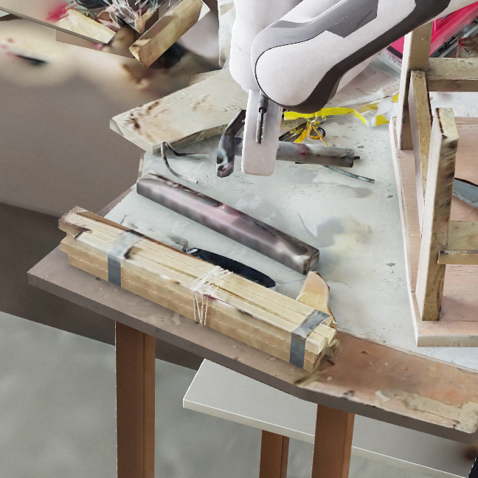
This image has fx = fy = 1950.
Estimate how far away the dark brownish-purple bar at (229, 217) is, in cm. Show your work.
True span: about 3.4 cm
Opposite edges: (221, 234), (234, 208)
Span in the image = sqrt((234 - 221)^2 + (234 - 208)^2) = 29 px
Depth = focal length * true span / span in the image = 1950 * 3.4 / 29 = 228.6 cm
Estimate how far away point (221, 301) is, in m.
2.06
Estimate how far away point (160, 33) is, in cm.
339.2
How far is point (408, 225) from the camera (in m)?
2.19
